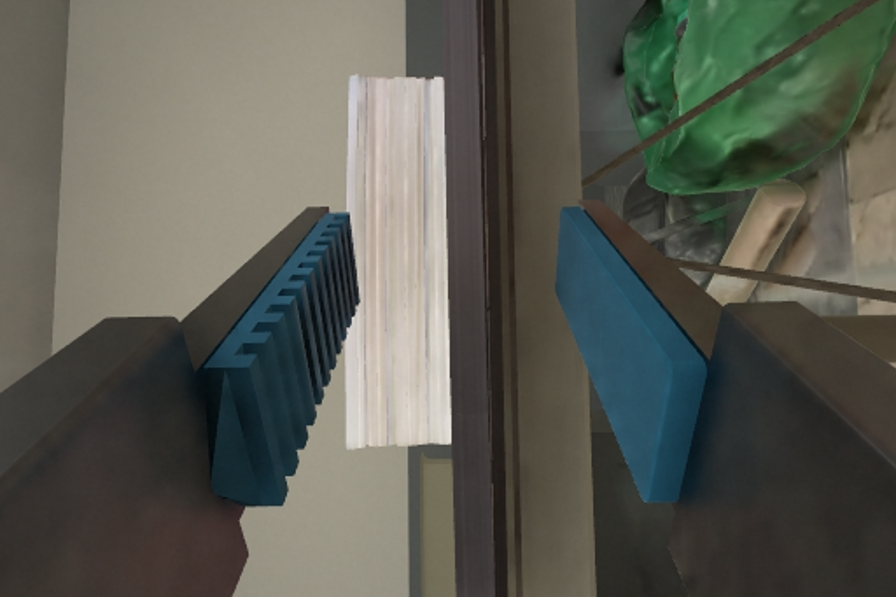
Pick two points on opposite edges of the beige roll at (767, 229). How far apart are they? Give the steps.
Actual size ~ 9.5 cm
Edges: (744, 215), (783, 238)
Apparent size = sqrt((783 - 744)**2 + (238 - 215)**2) = 45 px
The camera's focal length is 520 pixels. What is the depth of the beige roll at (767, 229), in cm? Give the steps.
Depth = focal length * actual size / apparent size = 520 * 9.5 / 45 = 109.8 cm
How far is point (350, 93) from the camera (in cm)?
68.1
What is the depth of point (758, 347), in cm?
3.4
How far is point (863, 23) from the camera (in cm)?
84.6
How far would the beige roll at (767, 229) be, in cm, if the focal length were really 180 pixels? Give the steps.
Depth = focal length * actual size / apparent size = 180 * 9.5 / 45 = 38.0 cm
